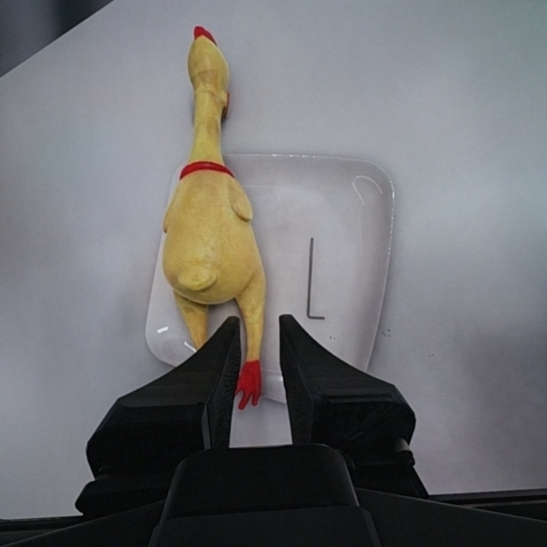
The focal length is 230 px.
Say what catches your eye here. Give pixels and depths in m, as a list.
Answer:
- yellow rubber chicken (198, 252): 0.172 m

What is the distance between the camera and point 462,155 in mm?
206

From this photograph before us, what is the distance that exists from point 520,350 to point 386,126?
226 millimetres

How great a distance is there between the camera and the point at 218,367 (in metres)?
0.072

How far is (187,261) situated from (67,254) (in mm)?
277

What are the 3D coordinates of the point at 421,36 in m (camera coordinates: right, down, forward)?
(0.140, -0.225, 0.219)

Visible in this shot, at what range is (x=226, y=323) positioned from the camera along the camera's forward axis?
0.351ft

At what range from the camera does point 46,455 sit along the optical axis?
0.319 metres

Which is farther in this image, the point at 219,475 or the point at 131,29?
the point at 131,29

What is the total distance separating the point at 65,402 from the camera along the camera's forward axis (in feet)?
1.032

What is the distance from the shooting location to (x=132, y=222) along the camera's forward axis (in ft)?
0.983

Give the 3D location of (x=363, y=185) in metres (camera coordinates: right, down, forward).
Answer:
(0.082, -0.080, 0.211)

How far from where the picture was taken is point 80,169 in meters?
0.329

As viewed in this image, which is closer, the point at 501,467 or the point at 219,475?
the point at 219,475

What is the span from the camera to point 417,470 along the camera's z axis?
0.203m

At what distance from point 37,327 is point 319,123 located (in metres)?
0.465

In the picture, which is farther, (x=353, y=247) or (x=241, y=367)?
(x=241, y=367)

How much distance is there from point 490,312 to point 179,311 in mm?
299
